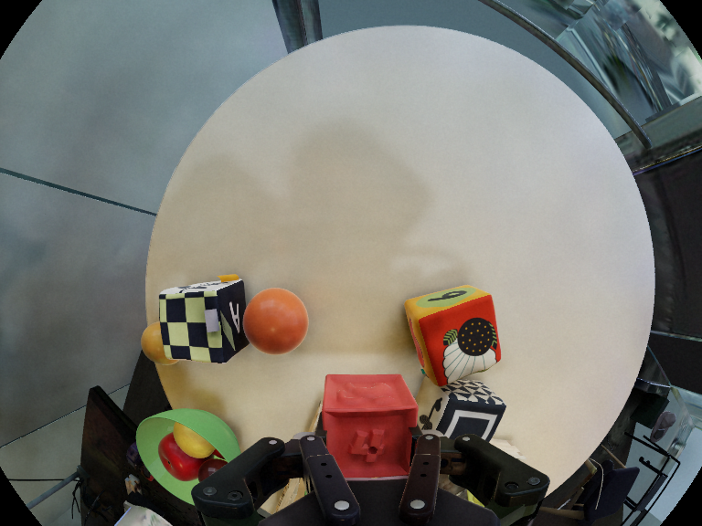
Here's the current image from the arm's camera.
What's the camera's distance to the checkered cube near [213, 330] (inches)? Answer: 9.3 inches.
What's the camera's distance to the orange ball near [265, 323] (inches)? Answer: 9.8 inches.
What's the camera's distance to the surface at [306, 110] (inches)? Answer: 12.8 inches.
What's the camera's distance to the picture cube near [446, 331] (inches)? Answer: 9.4 inches.
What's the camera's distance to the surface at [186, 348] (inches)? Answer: 9.4 inches.
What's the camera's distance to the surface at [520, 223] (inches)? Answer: 12.8 inches.
